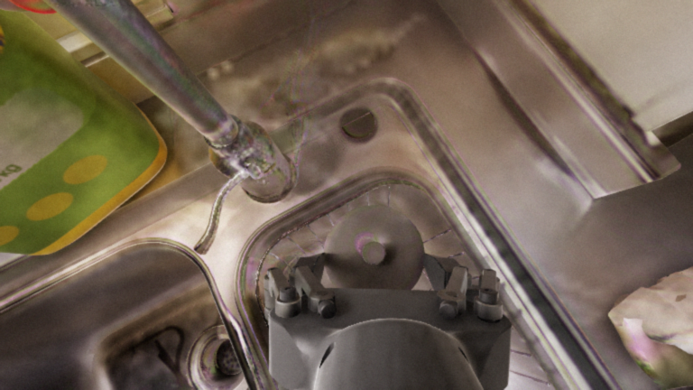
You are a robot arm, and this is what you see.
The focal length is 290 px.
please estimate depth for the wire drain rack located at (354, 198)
about 28.2 centimetres
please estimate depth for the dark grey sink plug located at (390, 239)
about 22.4 centimetres
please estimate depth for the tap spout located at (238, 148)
about 19.2 centimetres
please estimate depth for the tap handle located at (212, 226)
about 20.4 centimetres
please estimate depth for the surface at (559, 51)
about 22.6 centimetres
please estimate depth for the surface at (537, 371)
about 25.0 centimetres
